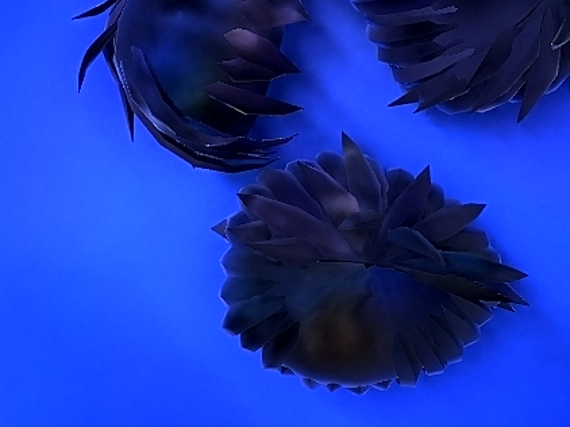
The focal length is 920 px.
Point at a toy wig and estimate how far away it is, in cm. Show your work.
Pixel: (291, 229)
Edge pixels: (272, 167), (440, 372)
Size in the image = sqrt((440 - 272)^2 + (372 - 167)^2) = 265 px
Physical size ≈ 5.3 cm
Depth = focal length * physical size / size in the image = 920 * 5.3 / 265 = 18.4 cm
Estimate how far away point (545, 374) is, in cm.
21.2
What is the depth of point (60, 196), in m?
0.222
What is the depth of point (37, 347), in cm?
22.6
